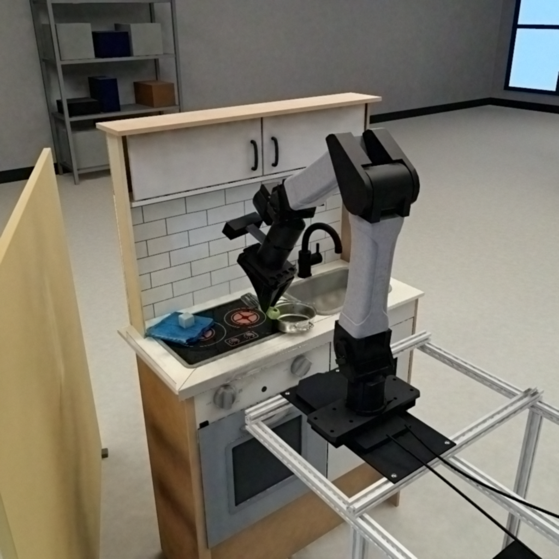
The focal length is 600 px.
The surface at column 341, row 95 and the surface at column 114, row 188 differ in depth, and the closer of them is the surface at column 114, row 188.
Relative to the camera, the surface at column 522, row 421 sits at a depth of 6.7 feet.
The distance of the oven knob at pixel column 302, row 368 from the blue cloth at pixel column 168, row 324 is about 1.0 feet.
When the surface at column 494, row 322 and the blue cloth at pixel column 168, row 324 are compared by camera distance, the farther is the surface at column 494, row 322.
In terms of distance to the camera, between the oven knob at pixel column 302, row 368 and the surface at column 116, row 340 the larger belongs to the surface at column 116, row 340.
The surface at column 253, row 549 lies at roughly 4.8 feet from the camera.
